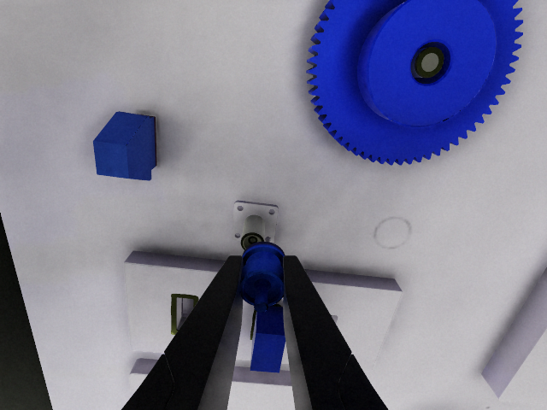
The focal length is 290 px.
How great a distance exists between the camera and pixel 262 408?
15.5 centimetres

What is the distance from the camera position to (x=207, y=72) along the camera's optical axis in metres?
0.097

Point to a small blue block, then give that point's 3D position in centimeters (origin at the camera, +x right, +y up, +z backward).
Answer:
(123, 159), at (-4.2, 1.3, -8.2)

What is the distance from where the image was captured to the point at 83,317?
0.139 meters

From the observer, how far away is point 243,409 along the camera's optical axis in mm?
155

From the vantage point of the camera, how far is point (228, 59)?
0.096m

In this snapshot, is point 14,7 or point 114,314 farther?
point 114,314

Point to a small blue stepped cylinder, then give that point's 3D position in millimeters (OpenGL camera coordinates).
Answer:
(257, 291), at (-4, -24, -81)

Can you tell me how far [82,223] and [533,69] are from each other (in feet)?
0.570

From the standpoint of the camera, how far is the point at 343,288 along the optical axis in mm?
123

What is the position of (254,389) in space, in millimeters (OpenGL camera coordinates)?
(-10, -94, -149)

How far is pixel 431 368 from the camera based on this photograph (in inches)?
6.13

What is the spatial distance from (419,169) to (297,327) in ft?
0.260

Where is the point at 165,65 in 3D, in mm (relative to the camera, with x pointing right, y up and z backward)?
(-35, 46, -96)

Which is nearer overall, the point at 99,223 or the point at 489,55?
the point at 489,55

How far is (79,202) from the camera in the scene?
0.379 feet

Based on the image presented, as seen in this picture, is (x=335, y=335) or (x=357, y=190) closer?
(x=335, y=335)

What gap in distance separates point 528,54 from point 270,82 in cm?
8.5

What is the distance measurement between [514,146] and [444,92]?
5.0cm
